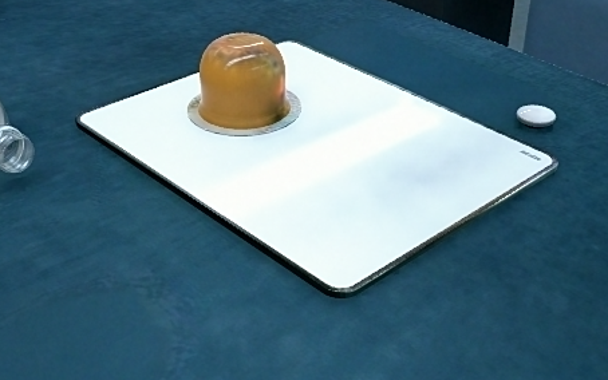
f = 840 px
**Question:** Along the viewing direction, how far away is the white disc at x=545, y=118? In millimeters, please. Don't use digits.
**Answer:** Six hundred thirty-seven millimetres

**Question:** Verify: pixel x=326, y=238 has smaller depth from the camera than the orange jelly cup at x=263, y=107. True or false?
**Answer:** True

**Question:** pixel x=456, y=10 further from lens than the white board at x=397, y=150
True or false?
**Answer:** True

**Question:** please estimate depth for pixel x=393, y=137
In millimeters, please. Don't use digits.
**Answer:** Six hundred twenty-two millimetres

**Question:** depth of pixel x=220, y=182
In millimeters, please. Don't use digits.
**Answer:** Five hundred seventy-one millimetres

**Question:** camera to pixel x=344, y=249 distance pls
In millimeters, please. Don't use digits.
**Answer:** Five hundred seven millimetres

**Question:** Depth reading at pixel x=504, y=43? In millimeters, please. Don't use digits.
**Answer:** One thousand ninety-seven millimetres

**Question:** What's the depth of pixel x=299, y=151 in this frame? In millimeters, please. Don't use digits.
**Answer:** Six hundred five millimetres

